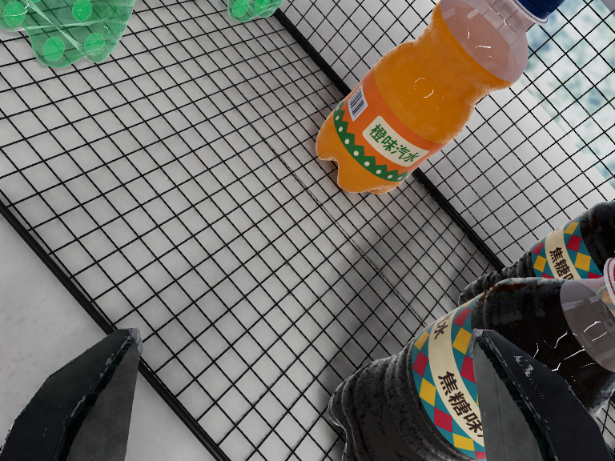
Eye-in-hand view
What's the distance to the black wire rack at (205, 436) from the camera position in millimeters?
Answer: That's 249 mm.
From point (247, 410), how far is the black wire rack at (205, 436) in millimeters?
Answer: Approximately 26 mm.
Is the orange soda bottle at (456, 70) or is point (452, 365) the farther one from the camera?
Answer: The orange soda bottle at (456, 70), by depth.
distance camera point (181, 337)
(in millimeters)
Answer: Depth: 271 mm.
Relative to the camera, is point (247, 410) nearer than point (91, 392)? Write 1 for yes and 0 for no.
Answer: 0
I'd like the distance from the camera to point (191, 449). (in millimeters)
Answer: The camera is 248 mm from point (191, 449).
